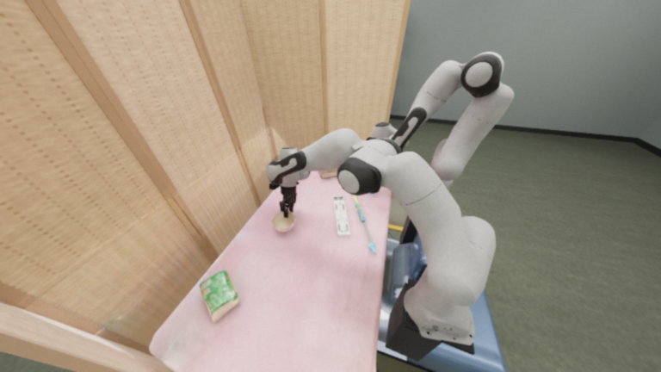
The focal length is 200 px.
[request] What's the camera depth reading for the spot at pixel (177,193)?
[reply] approximately 92.5 cm
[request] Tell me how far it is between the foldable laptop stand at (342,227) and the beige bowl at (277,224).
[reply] approximately 32.6 cm
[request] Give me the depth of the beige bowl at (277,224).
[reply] approximately 99.8 cm
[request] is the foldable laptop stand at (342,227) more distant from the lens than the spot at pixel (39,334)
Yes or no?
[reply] yes
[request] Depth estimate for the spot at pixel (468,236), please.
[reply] approximately 47.6 cm
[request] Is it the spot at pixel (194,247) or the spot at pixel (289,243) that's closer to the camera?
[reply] the spot at pixel (289,243)
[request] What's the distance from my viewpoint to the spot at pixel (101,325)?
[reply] approximately 75.0 cm
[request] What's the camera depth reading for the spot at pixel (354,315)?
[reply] approximately 69.2 cm
